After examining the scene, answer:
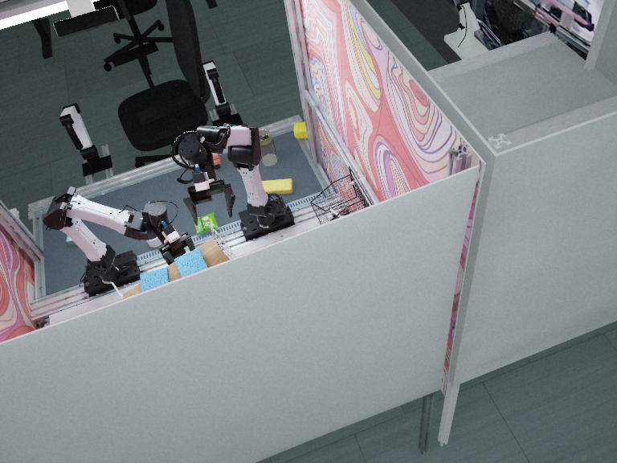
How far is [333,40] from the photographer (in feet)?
5.048

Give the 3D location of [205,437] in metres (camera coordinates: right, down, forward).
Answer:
(-0.257, 0.512, 1.386)

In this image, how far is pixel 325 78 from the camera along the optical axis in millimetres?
1782

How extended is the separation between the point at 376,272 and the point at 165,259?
2.760ft

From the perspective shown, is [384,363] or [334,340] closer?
[334,340]

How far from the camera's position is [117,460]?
51.76 inches

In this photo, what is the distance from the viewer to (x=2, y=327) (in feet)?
5.752

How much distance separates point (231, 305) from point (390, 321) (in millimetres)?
446

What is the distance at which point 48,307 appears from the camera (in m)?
2.030

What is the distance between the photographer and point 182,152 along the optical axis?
1.458m

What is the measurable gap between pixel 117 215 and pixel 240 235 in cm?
51.6

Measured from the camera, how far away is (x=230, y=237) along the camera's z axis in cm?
212.4

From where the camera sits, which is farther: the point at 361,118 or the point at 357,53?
the point at 361,118

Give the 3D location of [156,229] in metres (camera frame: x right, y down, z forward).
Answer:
(-0.480, -0.006, 1.755)

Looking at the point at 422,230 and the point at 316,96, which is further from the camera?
the point at 316,96

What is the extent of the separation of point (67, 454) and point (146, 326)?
1.583 feet

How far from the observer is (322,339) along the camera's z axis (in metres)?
1.216

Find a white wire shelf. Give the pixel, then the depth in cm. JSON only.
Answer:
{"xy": [216, 254], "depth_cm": 154.9}
